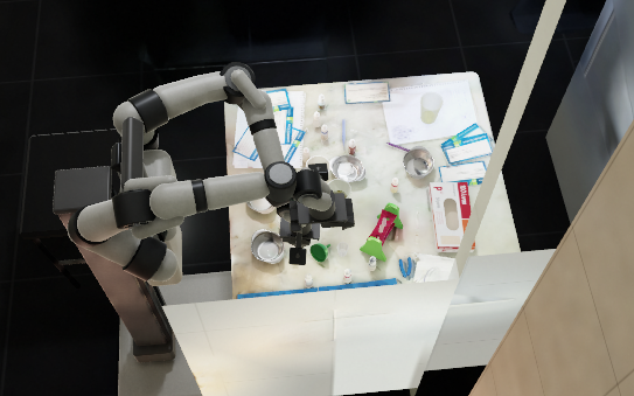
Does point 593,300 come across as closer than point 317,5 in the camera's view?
Yes

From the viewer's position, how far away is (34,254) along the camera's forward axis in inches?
122.33

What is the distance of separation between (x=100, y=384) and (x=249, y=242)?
1.002 meters

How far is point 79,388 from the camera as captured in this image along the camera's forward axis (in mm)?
2854

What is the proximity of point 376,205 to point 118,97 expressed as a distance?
5.313ft

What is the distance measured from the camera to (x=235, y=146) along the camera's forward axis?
239.0 cm

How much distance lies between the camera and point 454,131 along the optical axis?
241.8 cm

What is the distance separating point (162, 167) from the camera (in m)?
1.858

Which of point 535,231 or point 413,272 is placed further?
point 535,231

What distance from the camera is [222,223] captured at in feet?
10.399

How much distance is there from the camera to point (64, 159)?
2751 mm

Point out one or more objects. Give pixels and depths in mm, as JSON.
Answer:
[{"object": "white paper sheet", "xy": [446, 122], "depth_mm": 2434}, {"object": "steel bowl", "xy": [356, 173], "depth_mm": 2348}, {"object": "instruction card", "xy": [361, 96], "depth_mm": 2481}]

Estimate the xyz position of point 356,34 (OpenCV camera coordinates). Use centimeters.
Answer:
(18.0, -74.1, 363.4)

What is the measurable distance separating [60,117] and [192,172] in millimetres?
643

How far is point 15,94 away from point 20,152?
12.12 inches

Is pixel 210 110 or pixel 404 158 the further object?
pixel 210 110

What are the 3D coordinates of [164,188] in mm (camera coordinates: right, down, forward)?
(-289, -18, 1518)

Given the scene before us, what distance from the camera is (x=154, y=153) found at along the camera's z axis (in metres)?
1.873
